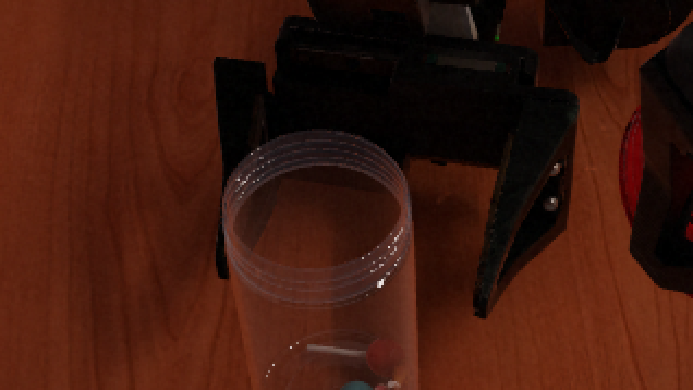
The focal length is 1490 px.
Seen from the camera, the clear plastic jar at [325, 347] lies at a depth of 49 centimeters.
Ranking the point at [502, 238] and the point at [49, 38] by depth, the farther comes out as the point at [49, 38].
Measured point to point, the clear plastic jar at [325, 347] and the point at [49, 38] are 28 centimeters apart.
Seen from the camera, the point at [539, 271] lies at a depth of 61 centimeters.
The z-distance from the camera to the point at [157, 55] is 70 centimeters.
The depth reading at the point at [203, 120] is 67 centimeters.
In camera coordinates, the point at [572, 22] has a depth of 62 centimeters.
